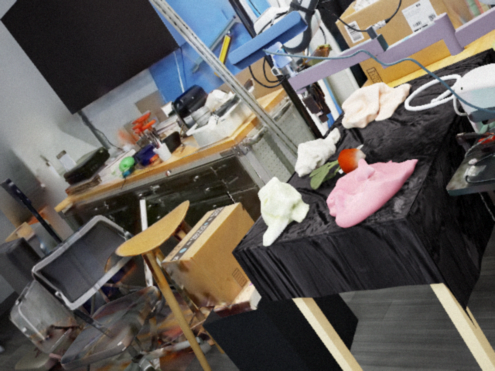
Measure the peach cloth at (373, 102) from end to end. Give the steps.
Physical size ≈ 24.1 cm
Opposite edges: (344, 114), (409, 88)
Apparent size = √((409 - 344)² + (114 - 88)²) = 70 px
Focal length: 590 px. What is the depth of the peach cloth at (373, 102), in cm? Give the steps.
Depth = focal length × physical size / apparent size = 590 × 24.1 / 70 = 203.1 cm
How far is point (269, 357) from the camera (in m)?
2.337
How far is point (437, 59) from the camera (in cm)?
217.8
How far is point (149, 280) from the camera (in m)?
3.322
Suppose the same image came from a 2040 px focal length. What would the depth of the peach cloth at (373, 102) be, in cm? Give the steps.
Depth = focal length × physical size / apparent size = 2040 × 24.1 / 70 = 702.3 cm
